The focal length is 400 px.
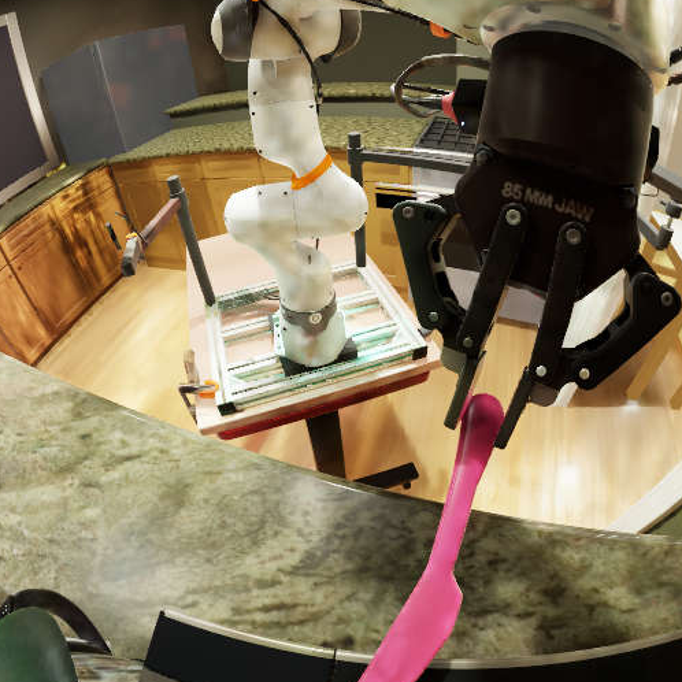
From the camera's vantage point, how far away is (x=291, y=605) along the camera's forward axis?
1.300ft

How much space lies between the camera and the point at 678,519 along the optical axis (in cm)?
45.8

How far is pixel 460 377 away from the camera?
0.175 meters

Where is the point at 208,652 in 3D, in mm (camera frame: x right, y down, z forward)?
(-59, 142, 134)

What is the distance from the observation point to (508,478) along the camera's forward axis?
1.417 m

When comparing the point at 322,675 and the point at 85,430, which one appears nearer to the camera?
the point at 322,675

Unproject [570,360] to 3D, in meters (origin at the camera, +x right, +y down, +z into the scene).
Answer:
(0.098, 0.008, 0.150)

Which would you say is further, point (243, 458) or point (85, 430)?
point (85, 430)

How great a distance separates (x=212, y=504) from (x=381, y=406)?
1.282 meters

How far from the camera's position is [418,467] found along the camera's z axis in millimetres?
1495

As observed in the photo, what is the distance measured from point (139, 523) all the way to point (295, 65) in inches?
28.36

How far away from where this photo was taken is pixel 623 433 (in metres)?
1.488

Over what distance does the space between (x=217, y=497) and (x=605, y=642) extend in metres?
0.564

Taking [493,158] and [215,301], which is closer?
[493,158]

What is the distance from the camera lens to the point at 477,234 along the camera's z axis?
0.157 meters

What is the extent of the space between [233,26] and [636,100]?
19.60 inches

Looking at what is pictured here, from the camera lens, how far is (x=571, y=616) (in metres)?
0.345
